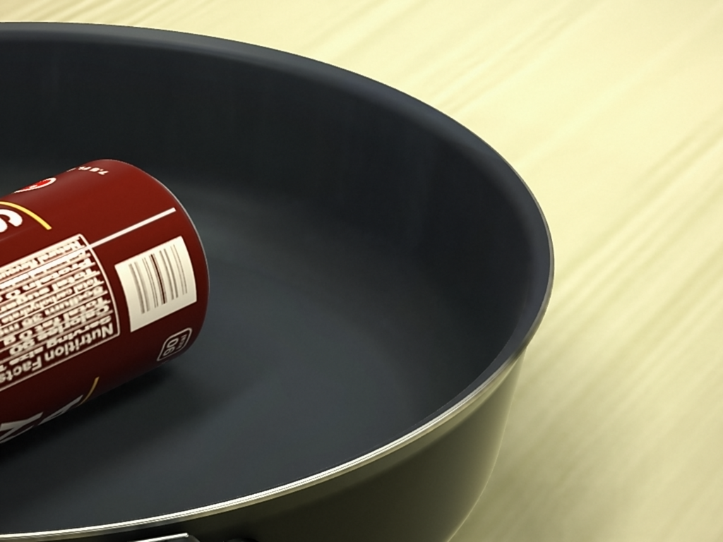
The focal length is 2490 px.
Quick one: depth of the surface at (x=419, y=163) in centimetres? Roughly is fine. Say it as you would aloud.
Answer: Seventy centimetres
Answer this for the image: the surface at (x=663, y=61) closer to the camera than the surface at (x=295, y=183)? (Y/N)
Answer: N
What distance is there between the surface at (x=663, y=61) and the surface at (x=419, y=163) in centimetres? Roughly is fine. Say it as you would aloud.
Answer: Twenty-two centimetres
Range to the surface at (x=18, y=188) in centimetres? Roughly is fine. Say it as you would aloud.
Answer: Seventy-six centimetres
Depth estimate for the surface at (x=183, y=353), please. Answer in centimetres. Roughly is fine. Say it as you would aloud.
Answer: Sixty-nine centimetres
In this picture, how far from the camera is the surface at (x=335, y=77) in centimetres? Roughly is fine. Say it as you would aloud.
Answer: Seventy-two centimetres
